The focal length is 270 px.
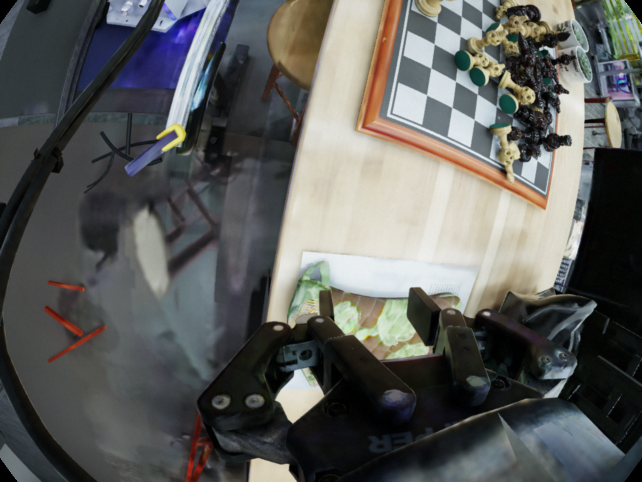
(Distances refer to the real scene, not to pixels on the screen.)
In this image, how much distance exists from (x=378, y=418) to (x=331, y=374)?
0.106 ft

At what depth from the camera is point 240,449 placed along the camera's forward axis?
2.44 inches

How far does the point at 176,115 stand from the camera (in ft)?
1.073

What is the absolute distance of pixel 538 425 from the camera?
0.025m

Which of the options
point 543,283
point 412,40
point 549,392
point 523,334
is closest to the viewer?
point 549,392

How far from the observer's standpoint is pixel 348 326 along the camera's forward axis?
323mm

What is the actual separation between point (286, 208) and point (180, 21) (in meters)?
0.391

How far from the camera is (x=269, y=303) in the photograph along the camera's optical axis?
1.070ft

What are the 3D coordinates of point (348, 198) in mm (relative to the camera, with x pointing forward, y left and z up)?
(305, -32, 49)

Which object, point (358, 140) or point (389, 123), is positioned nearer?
point (389, 123)

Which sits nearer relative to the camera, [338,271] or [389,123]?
[389,123]

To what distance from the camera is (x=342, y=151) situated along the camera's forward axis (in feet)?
0.951

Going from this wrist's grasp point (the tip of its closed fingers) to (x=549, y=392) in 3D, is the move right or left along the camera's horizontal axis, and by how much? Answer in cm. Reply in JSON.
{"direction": "right", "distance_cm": 5.2}

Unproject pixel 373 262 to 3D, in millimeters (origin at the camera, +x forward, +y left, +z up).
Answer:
(328, -65, -26)

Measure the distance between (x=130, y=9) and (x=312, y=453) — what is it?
537 mm

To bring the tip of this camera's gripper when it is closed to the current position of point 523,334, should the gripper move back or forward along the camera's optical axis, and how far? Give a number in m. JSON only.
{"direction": "back", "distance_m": 0.078}

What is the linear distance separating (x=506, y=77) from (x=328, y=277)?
0.361m

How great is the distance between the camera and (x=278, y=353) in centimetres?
10.2

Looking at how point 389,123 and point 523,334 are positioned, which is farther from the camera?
point 389,123

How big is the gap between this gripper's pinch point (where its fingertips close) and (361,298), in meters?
0.157

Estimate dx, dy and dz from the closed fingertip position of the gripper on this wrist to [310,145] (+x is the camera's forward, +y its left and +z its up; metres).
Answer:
(0.117, 0.043, 0.143)

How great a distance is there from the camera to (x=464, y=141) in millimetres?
291

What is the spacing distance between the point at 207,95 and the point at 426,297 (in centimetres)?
40.7

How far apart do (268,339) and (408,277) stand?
0.281 meters

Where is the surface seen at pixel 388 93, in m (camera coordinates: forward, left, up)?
(0.261, -0.075, 0.164)

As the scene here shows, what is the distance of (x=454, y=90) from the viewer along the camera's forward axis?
0.272 m

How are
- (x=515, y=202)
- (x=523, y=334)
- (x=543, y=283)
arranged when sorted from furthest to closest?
(x=543, y=283) > (x=515, y=202) > (x=523, y=334)
